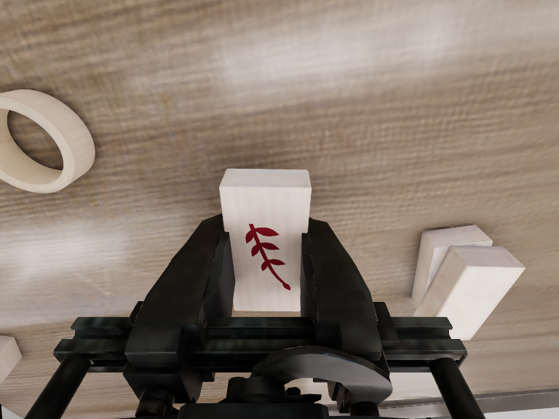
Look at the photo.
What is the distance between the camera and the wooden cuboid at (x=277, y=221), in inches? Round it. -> 3 inches.
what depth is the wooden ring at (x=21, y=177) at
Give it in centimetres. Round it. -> 12 centimetres.
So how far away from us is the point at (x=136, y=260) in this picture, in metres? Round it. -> 0.17 metres.
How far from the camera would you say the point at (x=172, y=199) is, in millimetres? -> 141 millimetres.
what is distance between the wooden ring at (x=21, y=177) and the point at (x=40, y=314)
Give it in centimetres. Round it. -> 13 centimetres.
